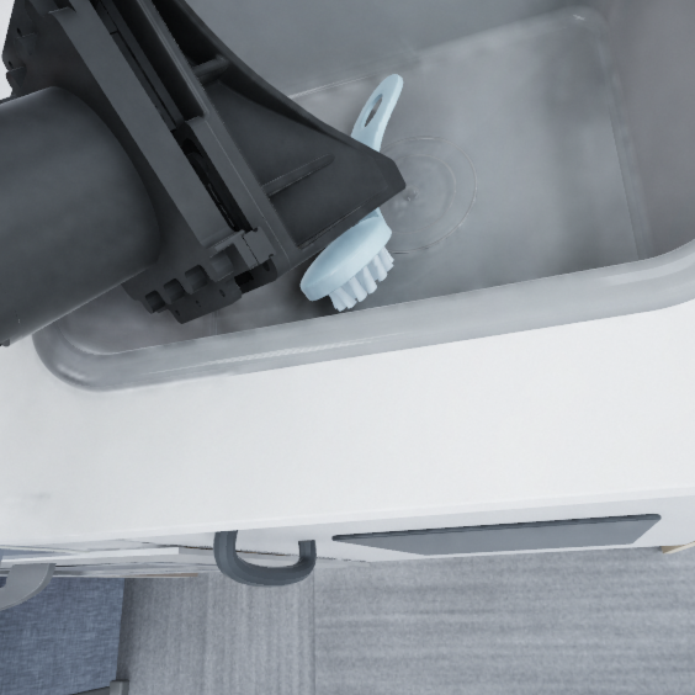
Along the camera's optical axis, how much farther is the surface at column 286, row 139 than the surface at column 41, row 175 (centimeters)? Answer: 5.5 cm.
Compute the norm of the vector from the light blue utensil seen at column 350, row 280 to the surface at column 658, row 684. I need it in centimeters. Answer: 65.4 cm.
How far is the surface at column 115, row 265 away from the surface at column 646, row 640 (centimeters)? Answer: 71.0 cm.
